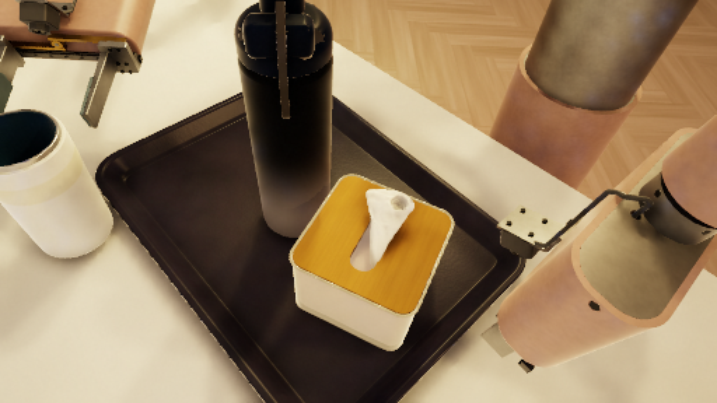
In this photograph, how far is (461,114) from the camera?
1.866 m

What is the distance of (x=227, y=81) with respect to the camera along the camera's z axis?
658 millimetres

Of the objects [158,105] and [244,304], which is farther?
[158,105]

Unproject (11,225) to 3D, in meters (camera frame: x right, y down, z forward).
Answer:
(-0.364, 0.026, 0.488)

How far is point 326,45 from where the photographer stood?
334 millimetres

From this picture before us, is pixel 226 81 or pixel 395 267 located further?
pixel 226 81

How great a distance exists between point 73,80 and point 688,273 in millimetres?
715

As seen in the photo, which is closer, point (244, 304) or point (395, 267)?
point (395, 267)

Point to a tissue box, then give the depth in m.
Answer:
(366, 263), 0.405 m

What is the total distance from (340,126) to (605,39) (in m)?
0.337

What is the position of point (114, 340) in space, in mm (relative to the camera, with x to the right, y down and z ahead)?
(-222, 127, 422)

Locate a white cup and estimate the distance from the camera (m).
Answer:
[35,168], 0.374 m

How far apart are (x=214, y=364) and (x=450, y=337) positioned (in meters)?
0.214

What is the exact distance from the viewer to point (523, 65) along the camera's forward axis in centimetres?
68.1

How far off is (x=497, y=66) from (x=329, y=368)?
1.944m

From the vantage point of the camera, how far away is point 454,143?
2.019 feet

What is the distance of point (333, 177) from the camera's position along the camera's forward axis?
0.560 metres

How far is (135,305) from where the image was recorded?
444mm

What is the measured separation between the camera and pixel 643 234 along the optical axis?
0.709ft
